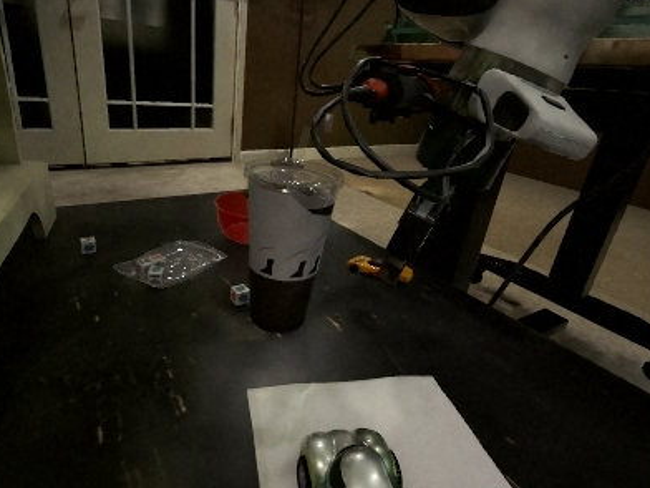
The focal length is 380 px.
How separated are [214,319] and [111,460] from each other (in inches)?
6.30

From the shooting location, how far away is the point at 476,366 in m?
0.38

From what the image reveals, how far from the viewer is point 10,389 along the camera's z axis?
0.885 feet

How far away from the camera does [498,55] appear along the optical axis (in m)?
0.30

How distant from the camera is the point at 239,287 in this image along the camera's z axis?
1.350 ft

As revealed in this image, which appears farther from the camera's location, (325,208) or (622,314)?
(622,314)

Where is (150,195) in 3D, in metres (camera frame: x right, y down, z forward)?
(-0.843, -0.235, 1.770)

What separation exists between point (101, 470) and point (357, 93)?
0.999 feet

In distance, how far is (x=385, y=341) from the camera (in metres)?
0.40

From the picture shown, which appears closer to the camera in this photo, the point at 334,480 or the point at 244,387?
the point at 334,480

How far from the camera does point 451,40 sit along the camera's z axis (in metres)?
0.40

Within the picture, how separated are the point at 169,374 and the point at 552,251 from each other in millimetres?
1949

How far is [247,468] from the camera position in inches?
9.80

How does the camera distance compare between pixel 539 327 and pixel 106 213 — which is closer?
pixel 106 213

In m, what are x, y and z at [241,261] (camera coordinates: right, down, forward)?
(-0.113, 0.023, 0.502)

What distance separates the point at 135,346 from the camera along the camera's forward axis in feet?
1.09

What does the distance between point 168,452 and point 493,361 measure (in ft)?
1.00

